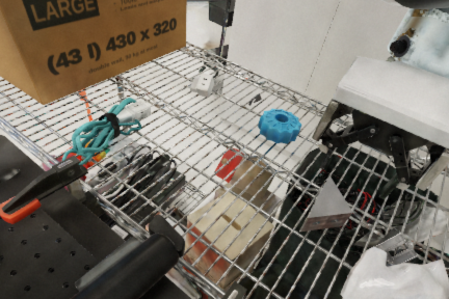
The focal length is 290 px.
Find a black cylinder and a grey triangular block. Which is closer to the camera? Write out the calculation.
Black cylinder: pixel (149, 266), depth ≈ 28.4 cm
Grey triangular block: pixel (328, 196), depth ≈ 44.6 cm
Comparison: 28.4 < 44.6
Closer: black cylinder
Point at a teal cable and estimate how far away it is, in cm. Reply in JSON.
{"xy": [121, 116], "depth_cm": 52.0}
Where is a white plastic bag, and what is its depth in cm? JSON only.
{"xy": [419, 290], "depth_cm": 34.3}
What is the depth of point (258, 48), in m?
1.406
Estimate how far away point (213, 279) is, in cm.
70.6
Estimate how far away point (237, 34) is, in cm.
142.7
